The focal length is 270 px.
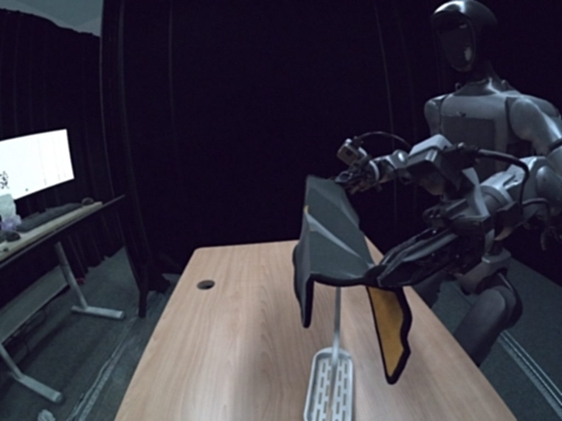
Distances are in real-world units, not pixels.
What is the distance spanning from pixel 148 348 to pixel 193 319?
0.403 feet

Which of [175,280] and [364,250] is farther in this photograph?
[175,280]

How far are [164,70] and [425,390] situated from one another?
6.967ft

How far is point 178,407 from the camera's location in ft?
1.030

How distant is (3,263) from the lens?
0.569m

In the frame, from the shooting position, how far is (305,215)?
334 millimetres

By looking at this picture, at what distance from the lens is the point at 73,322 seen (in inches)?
52.23

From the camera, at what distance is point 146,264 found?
1629mm

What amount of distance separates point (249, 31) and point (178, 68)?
54.8 centimetres

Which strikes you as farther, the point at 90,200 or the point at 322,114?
the point at 322,114

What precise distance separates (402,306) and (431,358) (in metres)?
0.288

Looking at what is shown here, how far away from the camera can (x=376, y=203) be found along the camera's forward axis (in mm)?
1825

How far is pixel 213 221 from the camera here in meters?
1.894

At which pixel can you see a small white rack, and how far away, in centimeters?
(325, 403), 32.0 centimeters

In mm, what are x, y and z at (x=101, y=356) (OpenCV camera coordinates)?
(-987, 803, 1085)

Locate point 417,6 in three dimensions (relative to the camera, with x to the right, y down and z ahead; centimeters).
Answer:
(102.0, -152.3, 140.0)

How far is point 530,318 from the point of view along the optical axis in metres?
1.006

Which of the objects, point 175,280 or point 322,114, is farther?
point 175,280
